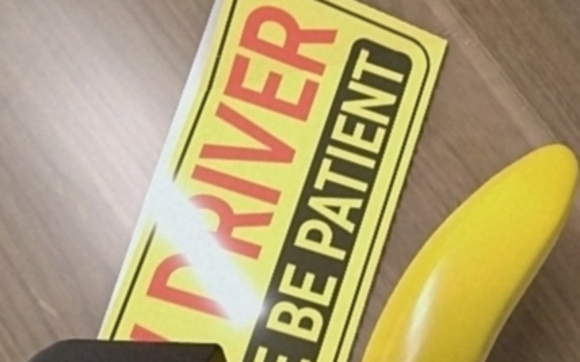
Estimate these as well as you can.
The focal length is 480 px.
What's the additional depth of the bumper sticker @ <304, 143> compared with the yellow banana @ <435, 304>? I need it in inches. 4.0 inches
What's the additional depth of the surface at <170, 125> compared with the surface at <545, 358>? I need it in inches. 1.9 inches
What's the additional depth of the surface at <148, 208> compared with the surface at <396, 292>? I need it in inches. 3.6 inches
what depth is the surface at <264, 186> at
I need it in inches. 8.7 inches
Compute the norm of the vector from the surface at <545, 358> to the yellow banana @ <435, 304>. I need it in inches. 4.5 inches
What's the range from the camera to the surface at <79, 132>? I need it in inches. 9.6 inches
